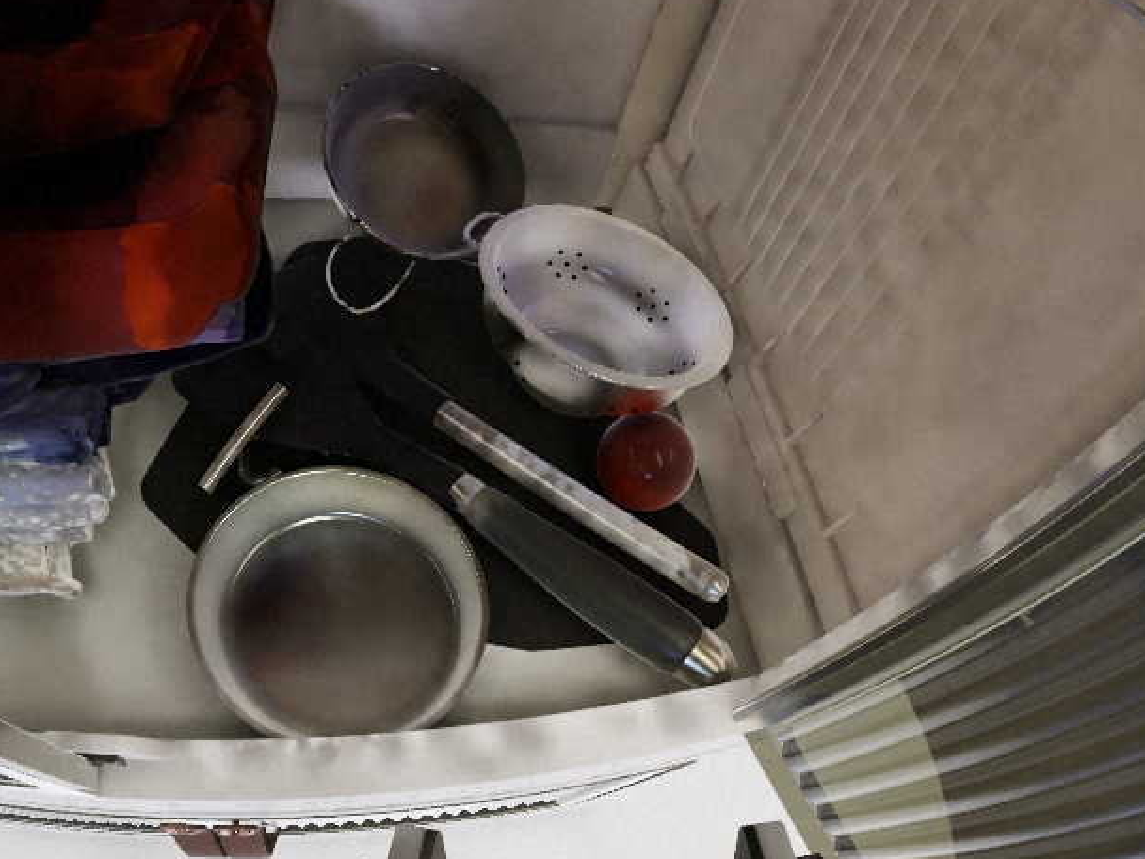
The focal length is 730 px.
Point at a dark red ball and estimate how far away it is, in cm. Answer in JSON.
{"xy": [645, 481], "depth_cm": 25.5}
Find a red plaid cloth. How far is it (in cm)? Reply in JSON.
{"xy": [66, 16], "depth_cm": 13.6}
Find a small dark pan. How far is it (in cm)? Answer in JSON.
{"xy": [390, 144], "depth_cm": 28.8}
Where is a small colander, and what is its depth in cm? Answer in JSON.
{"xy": [639, 326], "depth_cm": 30.9}
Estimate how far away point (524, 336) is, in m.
0.233
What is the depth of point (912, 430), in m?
0.199
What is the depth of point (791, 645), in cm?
23.9
